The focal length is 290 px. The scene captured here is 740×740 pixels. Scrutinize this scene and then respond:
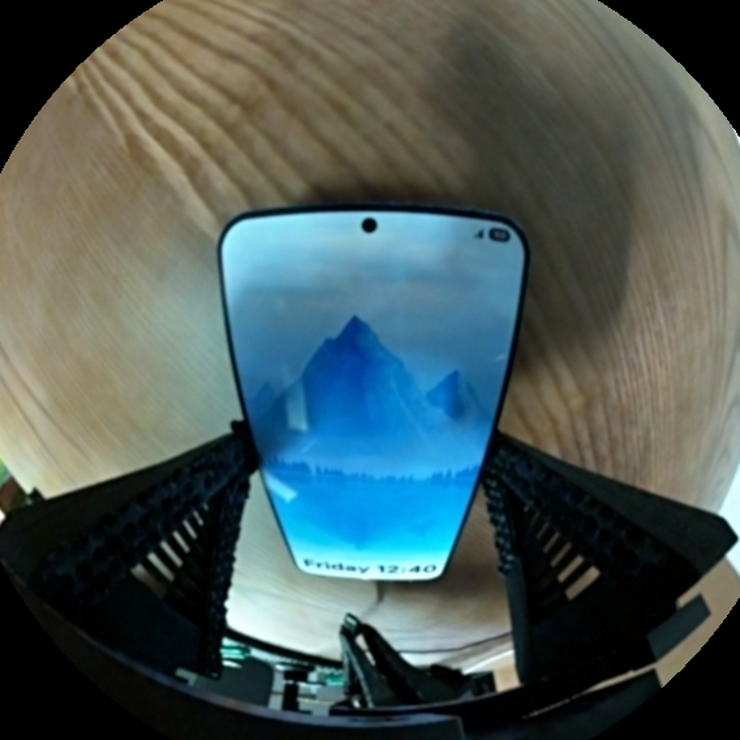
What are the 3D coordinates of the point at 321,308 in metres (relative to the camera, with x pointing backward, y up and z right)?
(-0.066, 0.014, -0.011)

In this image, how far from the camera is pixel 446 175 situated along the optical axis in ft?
0.264

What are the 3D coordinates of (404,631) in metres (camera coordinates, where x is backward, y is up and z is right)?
(-0.233, -0.289, 0.035)

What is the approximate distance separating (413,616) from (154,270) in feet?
1.075

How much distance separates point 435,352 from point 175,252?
0.327 feet

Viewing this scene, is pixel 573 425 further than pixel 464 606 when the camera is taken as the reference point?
No

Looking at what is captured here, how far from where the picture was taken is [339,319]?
0.219ft

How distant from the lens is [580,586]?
23.3cm

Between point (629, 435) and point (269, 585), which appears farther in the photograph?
point (269, 585)

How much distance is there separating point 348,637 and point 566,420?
17.5 centimetres

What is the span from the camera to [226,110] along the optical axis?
0.220ft

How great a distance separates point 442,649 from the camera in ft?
0.963

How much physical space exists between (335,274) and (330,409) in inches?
1.39

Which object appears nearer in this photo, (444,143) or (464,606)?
(444,143)

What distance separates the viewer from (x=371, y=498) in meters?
0.093

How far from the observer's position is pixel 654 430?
0.423 feet

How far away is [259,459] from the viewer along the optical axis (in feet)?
0.289

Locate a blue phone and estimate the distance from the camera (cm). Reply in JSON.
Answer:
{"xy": [394, 358], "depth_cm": 7.0}
